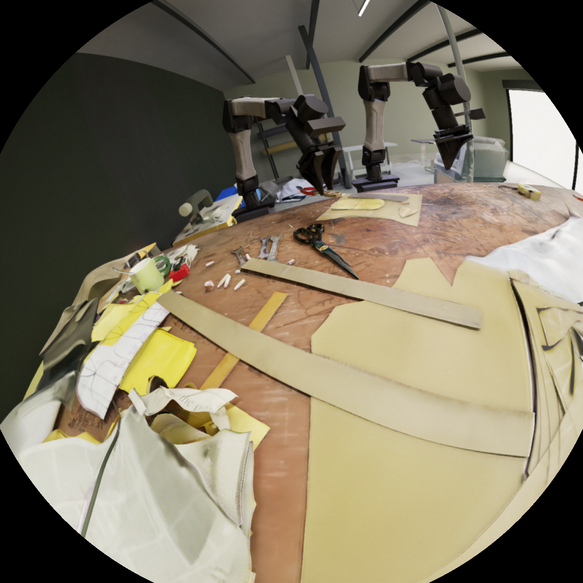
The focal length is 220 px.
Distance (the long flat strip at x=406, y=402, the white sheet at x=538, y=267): 345 millimeters
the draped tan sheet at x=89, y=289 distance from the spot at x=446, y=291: 1102 millimeters
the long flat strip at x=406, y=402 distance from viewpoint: 194 millimeters
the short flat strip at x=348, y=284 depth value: 360 millimeters
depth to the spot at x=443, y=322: 251 millimeters
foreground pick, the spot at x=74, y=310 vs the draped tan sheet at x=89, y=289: the spot at x=74, y=310
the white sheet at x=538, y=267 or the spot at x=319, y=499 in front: the spot at x=319, y=499
